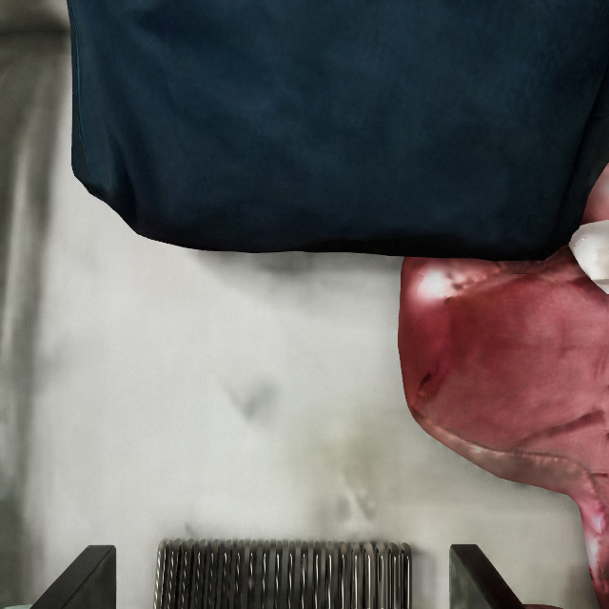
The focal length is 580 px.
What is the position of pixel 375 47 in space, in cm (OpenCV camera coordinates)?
(1.5, -5.6, 12.6)

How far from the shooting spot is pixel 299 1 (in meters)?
0.13

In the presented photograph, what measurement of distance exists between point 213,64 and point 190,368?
106mm

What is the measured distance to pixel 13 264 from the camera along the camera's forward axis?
0.21 metres

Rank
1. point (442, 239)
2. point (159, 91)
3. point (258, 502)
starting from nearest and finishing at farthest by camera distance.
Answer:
point (159, 91) → point (442, 239) → point (258, 502)

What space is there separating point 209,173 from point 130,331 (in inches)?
3.28

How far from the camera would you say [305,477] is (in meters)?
0.20

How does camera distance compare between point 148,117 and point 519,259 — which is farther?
point 519,259

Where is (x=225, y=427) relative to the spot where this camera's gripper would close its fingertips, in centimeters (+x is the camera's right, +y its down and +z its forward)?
(-2.2, -2.9, 3.9)

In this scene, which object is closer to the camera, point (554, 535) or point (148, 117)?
point (148, 117)

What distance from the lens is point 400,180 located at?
0.15 meters

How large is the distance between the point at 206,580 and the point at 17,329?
110 mm

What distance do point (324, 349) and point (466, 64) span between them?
115mm

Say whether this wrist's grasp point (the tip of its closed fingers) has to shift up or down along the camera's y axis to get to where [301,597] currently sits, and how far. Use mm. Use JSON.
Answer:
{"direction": "down", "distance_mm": 19}

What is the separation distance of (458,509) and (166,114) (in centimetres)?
15.6

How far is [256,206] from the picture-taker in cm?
15.4

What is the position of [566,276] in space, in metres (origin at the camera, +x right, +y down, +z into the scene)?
(0.083, -0.009, 0.184)

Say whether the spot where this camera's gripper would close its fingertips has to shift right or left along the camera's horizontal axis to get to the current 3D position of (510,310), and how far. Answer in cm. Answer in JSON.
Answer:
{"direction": "right", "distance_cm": 6.9}

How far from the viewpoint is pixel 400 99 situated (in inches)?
5.07

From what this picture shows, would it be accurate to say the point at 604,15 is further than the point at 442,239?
No

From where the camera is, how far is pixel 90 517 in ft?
0.64

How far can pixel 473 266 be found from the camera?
0.611 ft

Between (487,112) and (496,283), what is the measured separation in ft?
0.24

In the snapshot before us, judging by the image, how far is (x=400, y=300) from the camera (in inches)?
8.18

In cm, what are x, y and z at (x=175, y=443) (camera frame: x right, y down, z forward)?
(-4.5, 4.8, 20.0)

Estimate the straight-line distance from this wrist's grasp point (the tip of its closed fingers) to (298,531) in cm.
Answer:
3.3

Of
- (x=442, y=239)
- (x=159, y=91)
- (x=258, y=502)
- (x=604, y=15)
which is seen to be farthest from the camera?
(x=258, y=502)
